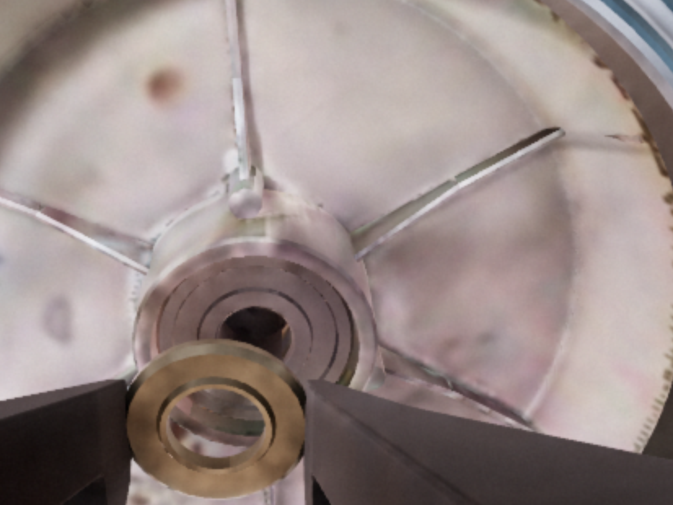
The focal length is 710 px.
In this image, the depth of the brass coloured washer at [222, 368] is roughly 90 millimeters.
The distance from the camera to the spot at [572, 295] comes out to 129 millimeters.
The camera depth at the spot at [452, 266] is 127 millimeters.
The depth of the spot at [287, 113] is 113 millimeters.
